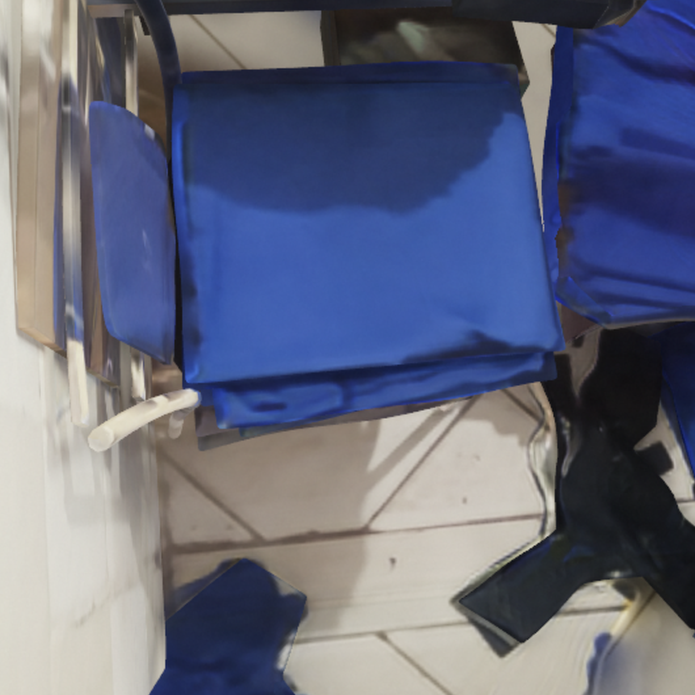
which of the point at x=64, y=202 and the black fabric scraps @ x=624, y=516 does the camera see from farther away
black fabric scraps @ x=624, y=516
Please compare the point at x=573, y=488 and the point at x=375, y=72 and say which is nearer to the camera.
point at x=375, y=72
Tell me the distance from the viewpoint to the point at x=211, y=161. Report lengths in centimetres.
109.0
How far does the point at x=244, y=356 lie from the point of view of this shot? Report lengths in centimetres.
108.6
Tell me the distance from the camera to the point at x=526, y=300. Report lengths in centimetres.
110.8
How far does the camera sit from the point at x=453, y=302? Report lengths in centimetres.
110.2
